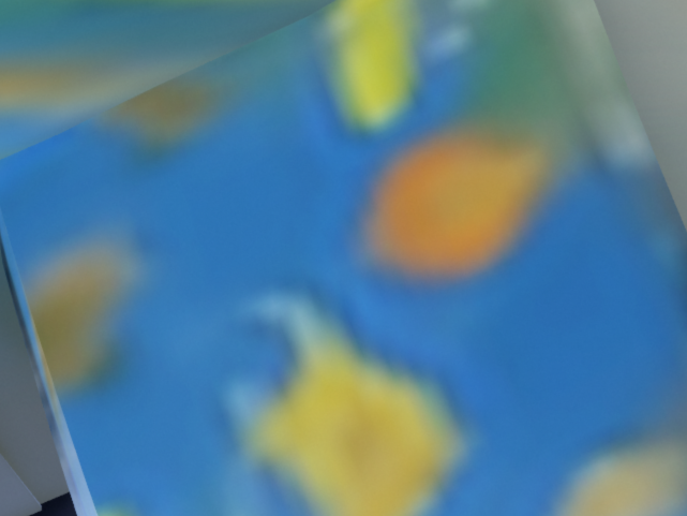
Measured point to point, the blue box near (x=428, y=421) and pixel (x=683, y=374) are 3.4 cm apart.
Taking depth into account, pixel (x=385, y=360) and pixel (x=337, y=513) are 2.4 cm apart.
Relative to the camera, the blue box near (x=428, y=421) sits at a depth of 40.1 cm.
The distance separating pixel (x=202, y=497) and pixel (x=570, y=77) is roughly 8.2 cm.
